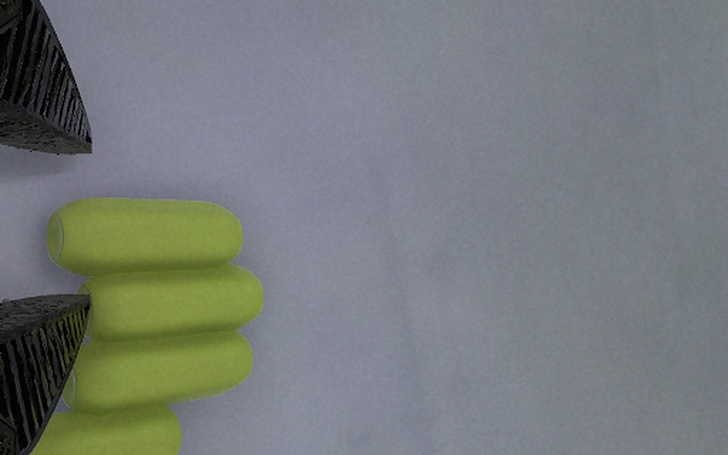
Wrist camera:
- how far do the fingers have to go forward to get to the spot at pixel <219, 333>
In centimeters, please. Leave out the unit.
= 2.7
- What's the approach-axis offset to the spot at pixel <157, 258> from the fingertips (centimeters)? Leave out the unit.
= 0.8
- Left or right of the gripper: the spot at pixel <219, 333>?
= right
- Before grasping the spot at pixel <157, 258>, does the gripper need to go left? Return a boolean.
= False
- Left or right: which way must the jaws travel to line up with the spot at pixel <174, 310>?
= right
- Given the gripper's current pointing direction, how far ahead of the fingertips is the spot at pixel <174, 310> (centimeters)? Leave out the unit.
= 1.0
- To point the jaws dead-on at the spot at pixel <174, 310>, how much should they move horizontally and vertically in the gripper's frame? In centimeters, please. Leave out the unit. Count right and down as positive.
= (2.2, 2.3)
